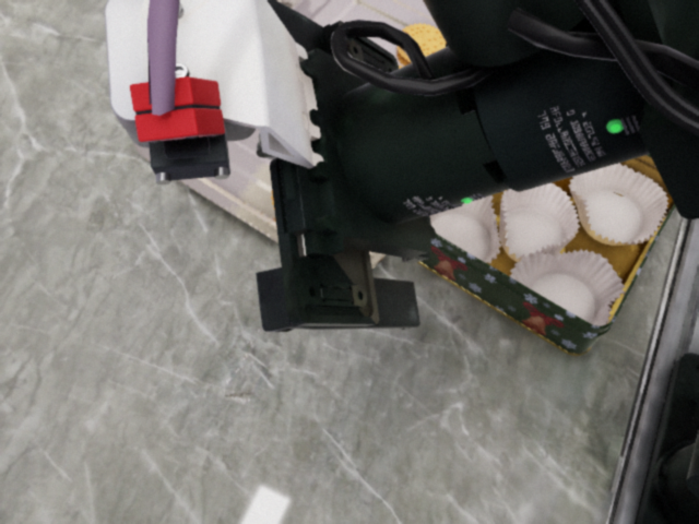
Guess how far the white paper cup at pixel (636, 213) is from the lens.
approx. 22.8 inches
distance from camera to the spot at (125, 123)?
approx. 7.7 inches
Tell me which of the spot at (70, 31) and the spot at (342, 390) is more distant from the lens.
the spot at (70, 31)
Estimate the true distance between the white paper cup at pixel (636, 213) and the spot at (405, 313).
approx. 14.4 inches
